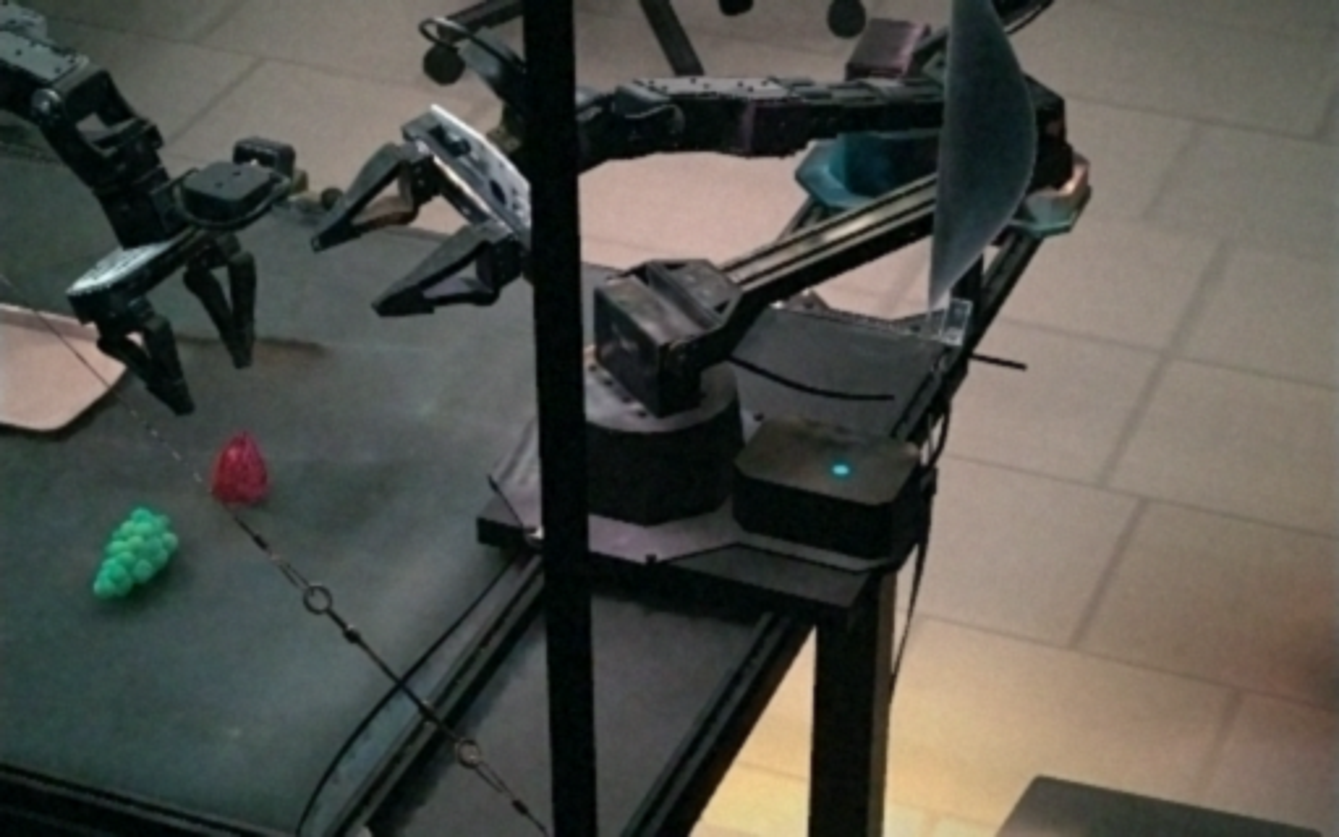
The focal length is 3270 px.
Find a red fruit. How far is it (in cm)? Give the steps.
Location: (234, 487)
Endpoints: (240, 432), (240, 504)
Size in pixels = 504 − 432 = 72 px
True size ≈ 5.2 cm
Distance from the camera = focal length × true size ÷ size in pixels = 3270 × 5.2 ÷ 72 = 236.2 cm
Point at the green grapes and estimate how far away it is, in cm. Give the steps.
Location: (129, 563)
Endpoints: (112, 537), (151, 576)
Size in pixels = √((151 − 112)² + (576 − 537)²) = 55 px
True size ≈ 3.7 cm
Distance from the camera = focal length × true size ÷ size in pixels = 3270 × 3.7 ÷ 55 = 220.0 cm
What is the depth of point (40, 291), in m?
2.555
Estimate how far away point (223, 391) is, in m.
2.433
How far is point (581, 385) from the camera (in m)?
1.727
